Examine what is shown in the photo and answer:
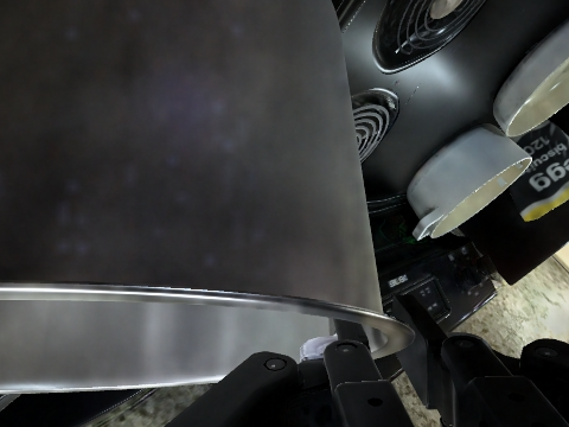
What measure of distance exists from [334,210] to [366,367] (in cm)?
3.9

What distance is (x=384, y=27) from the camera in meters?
0.526

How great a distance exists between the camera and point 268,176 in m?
0.092

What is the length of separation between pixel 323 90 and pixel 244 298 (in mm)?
70

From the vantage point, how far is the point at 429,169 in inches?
34.77

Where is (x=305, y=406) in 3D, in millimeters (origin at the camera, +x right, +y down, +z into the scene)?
(5, 47, 114)

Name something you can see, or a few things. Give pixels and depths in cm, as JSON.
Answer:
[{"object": "pot", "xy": [479, 153], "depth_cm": 84.3}]

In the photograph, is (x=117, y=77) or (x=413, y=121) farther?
(x=413, y=121)

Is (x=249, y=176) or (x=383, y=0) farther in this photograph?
(x=383, y=0)

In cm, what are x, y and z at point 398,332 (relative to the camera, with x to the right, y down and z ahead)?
(2.7, 2.9, 11.1)

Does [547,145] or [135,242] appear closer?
[135,242]

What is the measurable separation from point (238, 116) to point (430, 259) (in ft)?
3.033

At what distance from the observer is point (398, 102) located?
63.7cm

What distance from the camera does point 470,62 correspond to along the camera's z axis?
66.3 cm

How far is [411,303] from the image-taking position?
154 millimetres

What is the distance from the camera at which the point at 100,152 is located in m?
0.076

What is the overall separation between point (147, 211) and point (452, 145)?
34.14 inches

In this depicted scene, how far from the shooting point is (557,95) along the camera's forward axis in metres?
0.931
